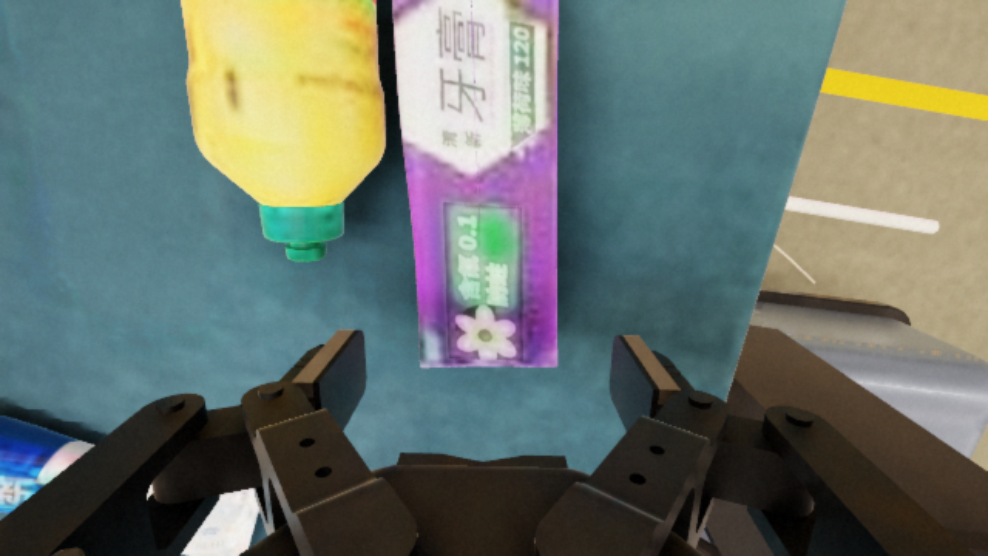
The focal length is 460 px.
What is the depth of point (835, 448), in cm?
8.7
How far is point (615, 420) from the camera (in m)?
0.228
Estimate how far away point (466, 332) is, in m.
0.173
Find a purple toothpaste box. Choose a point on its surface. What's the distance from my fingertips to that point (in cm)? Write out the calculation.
Where the fingertips would meet: pixel (488, 355), depth ~ 15.2 cm
Purple toothpaste box: pixel (499, 280), depth ~ 16.7 cm
Ahead = object depth - fingertip depth = 16.7 - 15.2 = 1.5 cm
Right of the fingertips ~ 0.4 cm
Down from the fingertips ~ -2.5 cm
Distance = sqrt(ahead**2 + right**2 + down**2) = sqrt(1.5**2 + 0.4**2 + (-2.5)**2) = 2.9 cm
